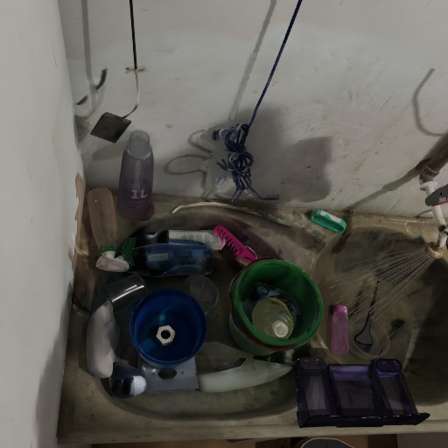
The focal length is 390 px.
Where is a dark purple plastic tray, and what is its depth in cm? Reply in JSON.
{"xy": [384, 389], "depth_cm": 87.6}
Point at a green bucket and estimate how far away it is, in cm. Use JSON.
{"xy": [244, 332], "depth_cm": 81.0}
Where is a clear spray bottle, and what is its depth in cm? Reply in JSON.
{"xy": [103, 207], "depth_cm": 94.3}
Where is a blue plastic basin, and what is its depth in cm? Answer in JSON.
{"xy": [178, 309], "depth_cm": 92.8}
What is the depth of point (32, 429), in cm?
54.2
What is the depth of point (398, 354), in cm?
119.9
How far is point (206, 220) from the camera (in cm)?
108.1
